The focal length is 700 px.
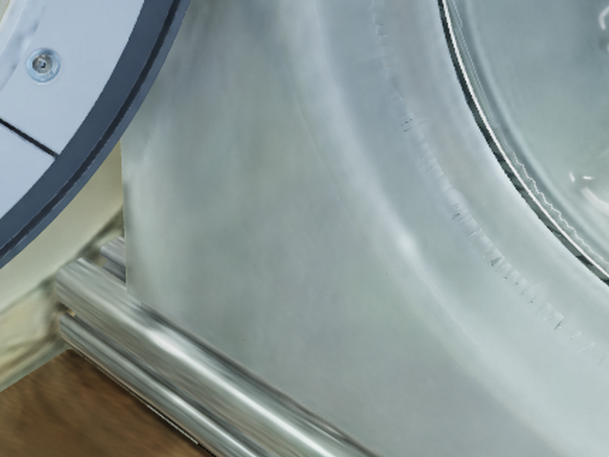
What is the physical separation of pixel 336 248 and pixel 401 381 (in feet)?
0.135

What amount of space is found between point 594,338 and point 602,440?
0.088 feet

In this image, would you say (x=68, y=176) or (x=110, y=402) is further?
(x=110, y=402)

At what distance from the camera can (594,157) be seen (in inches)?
7.94

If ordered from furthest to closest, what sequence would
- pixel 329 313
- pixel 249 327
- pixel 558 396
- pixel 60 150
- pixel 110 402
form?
pixel 110 402 > pixel 249 327 > pixel 329 313 > pixel 558 396 > pixel 60 150

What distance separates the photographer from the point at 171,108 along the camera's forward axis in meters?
0.203

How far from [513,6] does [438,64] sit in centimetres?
3.4

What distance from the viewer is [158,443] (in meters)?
0.254

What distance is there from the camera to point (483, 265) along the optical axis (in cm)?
19.2

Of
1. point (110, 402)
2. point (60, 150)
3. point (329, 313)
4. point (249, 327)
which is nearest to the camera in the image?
point (60, 150)

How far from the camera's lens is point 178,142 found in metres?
0.208

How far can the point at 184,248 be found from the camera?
228mm

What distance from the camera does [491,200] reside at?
0.623ft

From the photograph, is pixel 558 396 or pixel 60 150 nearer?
pixel 60 150

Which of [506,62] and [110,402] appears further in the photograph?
[110,402]

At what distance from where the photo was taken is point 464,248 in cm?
19.1

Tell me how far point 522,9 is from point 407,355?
10.1 cm

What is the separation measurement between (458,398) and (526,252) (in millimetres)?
42

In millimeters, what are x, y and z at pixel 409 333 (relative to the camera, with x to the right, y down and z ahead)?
(27, 27, 187)

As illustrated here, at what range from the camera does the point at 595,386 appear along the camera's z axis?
0.182 meters

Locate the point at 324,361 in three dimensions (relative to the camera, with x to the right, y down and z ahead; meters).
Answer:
(0.006, 0.040, 0.211)

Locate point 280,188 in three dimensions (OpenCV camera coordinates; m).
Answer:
(-0.007, -0.011, 0.192)

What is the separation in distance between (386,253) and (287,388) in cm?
7.0
